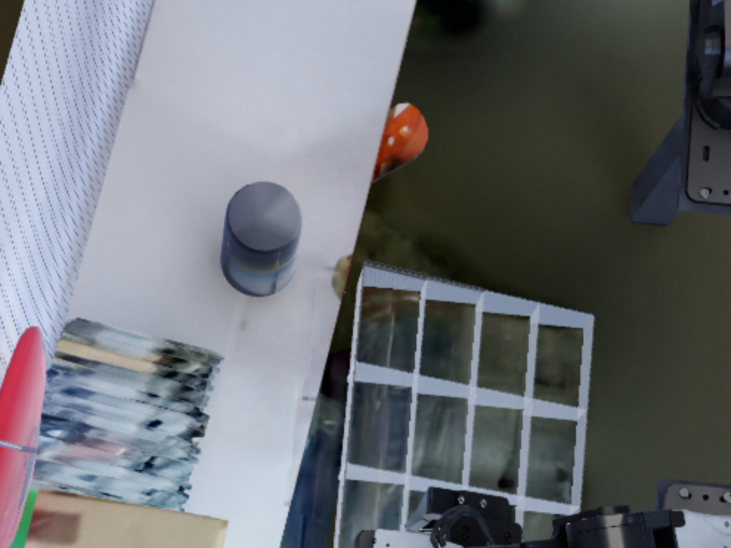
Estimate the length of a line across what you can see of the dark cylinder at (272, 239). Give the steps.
Real size ≈ 6.6 cm
Endpoints: (223, 234), (299, 243)
Apparent size = √((299 − 223)² + (243 − 234)²) = 77 px
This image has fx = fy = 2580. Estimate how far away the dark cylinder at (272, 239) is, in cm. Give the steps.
Depth = focal length × real size ÷ apparent size = 2580 × 6.6 ÷ 77 = 221.1 cm
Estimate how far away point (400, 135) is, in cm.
271.0
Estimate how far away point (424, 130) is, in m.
2.71
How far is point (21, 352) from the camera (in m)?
1.87
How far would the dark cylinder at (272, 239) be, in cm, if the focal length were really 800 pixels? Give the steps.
Depth = focal length × real size ÷ apparent size = 800 × 6.6 ÷ 77 = 68.6 cm
